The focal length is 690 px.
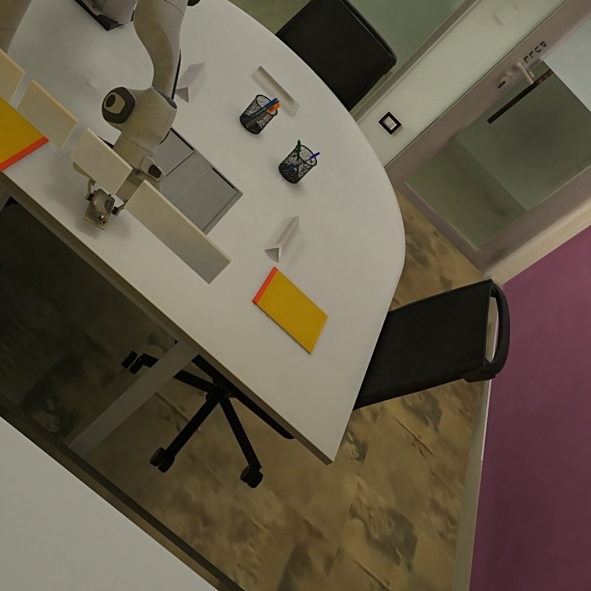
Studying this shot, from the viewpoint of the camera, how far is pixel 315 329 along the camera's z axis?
6.234 ft

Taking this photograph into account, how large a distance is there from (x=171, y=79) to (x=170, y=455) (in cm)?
115.6

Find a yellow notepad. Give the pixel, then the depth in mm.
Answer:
(291, 311), 1873 mm

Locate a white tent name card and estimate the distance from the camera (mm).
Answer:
[291, 230], 2036 mm

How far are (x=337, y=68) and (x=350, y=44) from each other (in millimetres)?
107

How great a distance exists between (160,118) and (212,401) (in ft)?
3.630

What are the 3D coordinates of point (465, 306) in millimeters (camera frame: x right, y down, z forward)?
(491, 31, 1989)

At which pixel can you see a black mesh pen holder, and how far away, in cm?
[253, 130], 226.4 cm

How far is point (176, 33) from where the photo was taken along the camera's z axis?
1.623 m

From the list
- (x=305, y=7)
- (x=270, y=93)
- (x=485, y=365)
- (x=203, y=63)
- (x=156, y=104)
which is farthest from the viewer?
(x=305, y=7)

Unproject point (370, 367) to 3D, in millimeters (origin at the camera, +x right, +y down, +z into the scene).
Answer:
(219, 211, 2003)

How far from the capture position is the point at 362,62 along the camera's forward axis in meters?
2.856

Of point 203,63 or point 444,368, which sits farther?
point 203,63

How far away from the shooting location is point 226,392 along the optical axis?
234.6 cm

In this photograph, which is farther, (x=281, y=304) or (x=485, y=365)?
(x=281, y=304)

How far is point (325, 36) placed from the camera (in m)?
2.856

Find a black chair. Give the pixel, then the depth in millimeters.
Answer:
(427, 357), 1877 millimeters

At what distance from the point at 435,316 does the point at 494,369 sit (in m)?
0.348

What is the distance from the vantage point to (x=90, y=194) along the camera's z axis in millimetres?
1566

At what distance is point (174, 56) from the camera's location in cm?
165.1

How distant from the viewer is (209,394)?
2.395m
